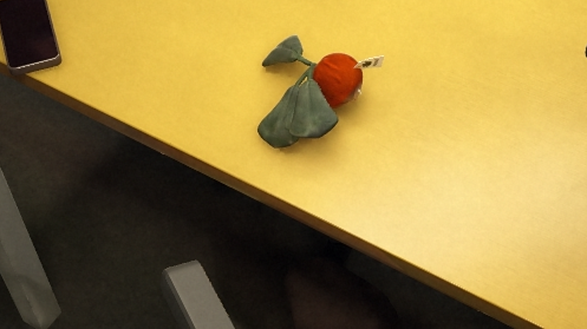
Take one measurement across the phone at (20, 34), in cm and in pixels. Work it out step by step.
Real span ≈ 7.5 cm
Edges: (1, 39), (53, 26)
Span in pixels = √((53 − 1)² + (39 − 26)²) = 54 px
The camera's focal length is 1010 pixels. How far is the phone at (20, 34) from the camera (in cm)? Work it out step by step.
Depth = focal length × real span / span in pixels = 1010 × 7.5 / 54 = 140.3 cm
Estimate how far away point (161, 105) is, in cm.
139.5
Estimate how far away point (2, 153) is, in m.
2.647
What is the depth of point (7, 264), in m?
2.090
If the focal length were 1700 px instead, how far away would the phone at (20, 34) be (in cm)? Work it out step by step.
Depth = focal length × real span / span in pixels = 1700 × 7.5 / 54 = 236.1 cm
